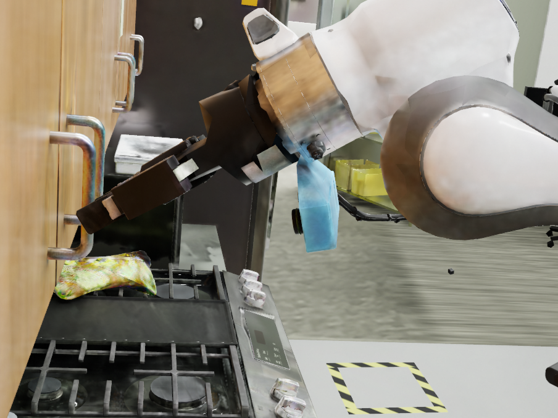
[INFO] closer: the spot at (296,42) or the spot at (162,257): the spot at (296,42)
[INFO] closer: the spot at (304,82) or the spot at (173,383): the spot at (304,82)
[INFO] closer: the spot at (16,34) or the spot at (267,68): the spot at (16,34)
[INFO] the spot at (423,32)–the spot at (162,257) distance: 160.0 cm
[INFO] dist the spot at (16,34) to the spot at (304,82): 19.6 cm
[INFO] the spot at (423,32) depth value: 52.2 cm
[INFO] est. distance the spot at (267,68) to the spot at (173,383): 92.8 cm
